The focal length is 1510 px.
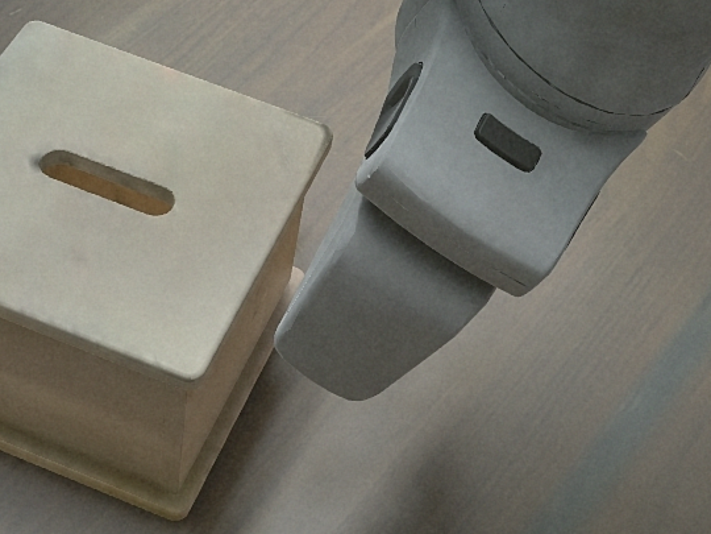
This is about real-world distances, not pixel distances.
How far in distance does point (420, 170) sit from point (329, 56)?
1.389 ft

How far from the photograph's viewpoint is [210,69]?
32.78 inches

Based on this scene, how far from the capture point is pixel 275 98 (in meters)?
0.82

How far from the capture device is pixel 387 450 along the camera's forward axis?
0.69m

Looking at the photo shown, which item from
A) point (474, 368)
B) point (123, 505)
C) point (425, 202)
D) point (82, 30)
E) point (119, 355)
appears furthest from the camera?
point (82, 30)

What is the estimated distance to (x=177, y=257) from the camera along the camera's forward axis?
1.977ft

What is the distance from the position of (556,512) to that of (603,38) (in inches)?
12.02

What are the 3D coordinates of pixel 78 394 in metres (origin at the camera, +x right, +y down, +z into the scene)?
(-0.114, 0.053, 0.621)

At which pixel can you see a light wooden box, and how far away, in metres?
(171, 361), 0.570 metres

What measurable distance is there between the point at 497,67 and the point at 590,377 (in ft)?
1.02

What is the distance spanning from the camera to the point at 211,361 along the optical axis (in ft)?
1.89

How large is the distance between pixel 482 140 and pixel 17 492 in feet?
1.00

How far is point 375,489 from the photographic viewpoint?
678 millimetres

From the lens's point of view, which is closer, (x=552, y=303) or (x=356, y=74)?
(x=552, y=303)

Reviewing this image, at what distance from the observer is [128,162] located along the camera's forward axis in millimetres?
631

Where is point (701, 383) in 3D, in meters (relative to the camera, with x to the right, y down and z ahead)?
(0.168, 0.056, 0.743)

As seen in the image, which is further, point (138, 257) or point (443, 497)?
point (443, 497)

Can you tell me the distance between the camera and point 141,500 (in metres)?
0.65
